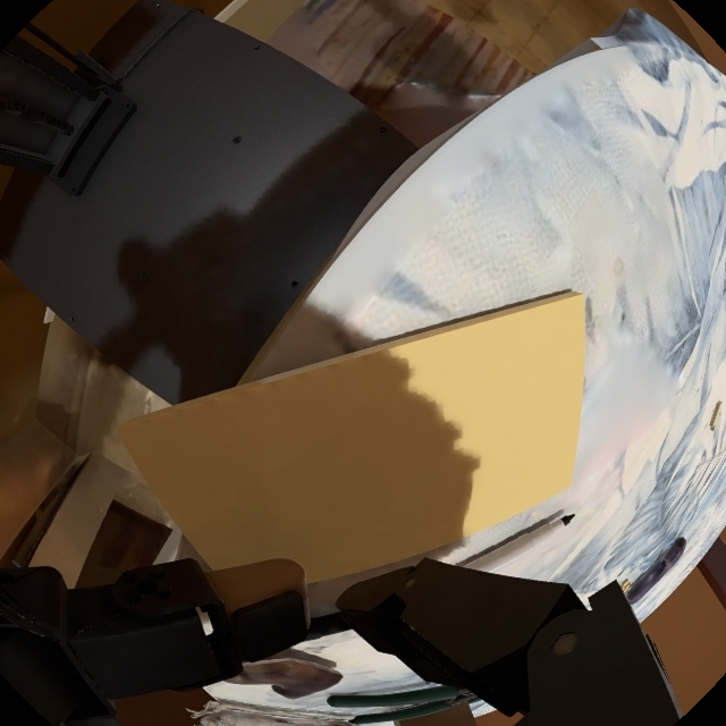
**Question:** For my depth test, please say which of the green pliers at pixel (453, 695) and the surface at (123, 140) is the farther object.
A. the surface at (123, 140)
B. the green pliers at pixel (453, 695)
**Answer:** A

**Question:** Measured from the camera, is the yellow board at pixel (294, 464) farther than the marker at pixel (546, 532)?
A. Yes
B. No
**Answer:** B

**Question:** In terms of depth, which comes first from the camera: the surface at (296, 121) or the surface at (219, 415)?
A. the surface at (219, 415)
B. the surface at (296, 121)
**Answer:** A

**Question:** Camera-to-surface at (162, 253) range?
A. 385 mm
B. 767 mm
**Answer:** A

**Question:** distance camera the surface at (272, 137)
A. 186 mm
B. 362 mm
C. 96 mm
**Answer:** B

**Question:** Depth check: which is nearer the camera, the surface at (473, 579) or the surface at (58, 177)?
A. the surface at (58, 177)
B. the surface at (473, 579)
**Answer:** B

